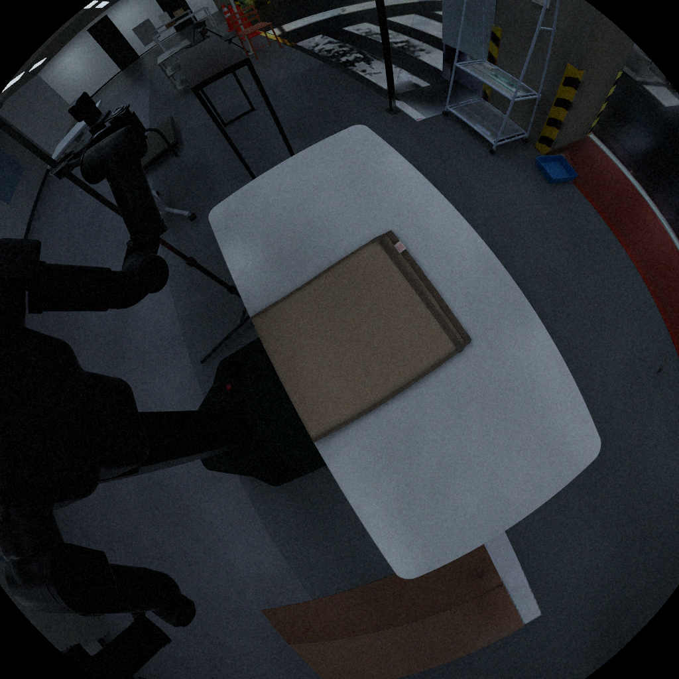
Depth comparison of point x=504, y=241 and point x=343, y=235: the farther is point x=504, y=241.
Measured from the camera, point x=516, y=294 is 58.3 centimetres away.
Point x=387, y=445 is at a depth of 58.3 centimetres.
